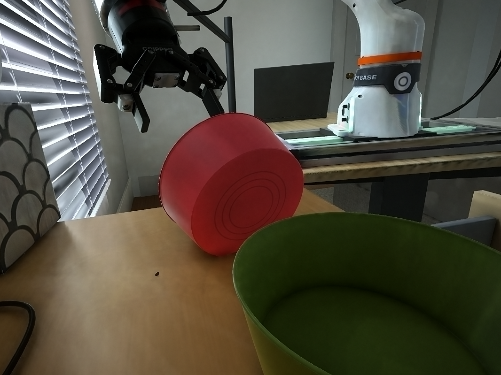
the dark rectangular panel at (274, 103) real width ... 0.36 m
